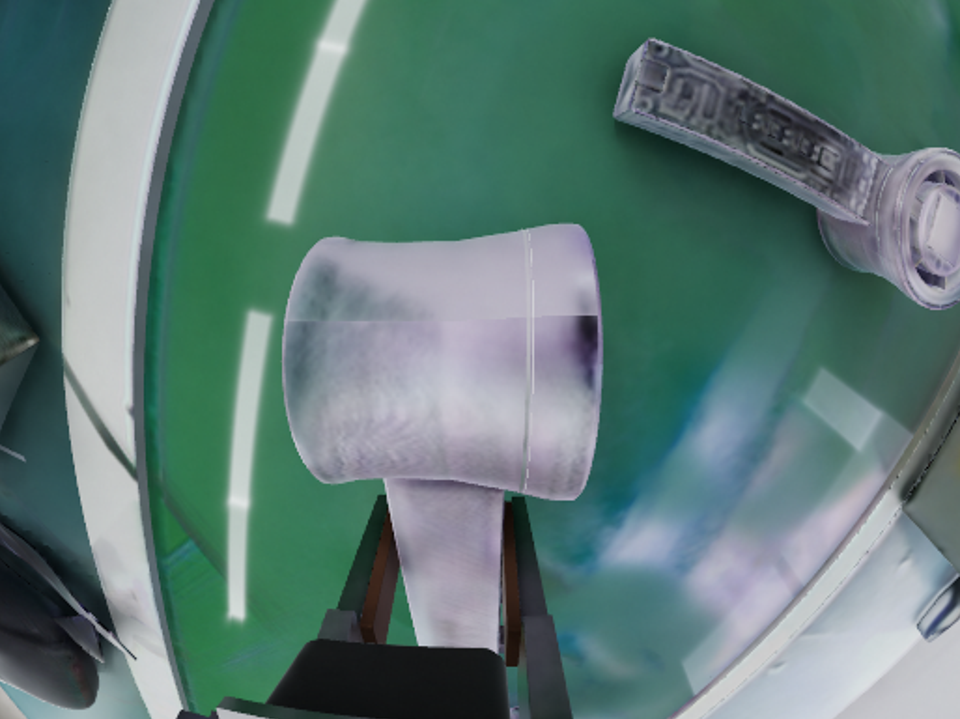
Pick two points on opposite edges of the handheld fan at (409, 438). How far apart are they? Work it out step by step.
Real size ≈ 5.2 cm
Opposite edges: (293, 438), (595, 438)
Size in pixels = 595 − 293 = 302 px
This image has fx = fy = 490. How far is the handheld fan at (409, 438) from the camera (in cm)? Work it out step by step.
Distance = focal length × real size ÷ size in pixels = 490 × 5.2 ÷ 302 = 8.4 cm
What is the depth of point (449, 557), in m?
0.121
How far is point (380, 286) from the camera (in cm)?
8.1
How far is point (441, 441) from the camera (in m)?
0.084
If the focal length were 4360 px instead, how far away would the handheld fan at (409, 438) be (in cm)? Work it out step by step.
Distance = focal length × real size ÷ size in pixels = 4360 × 5.2 ÷ 302 = 75.1 cm
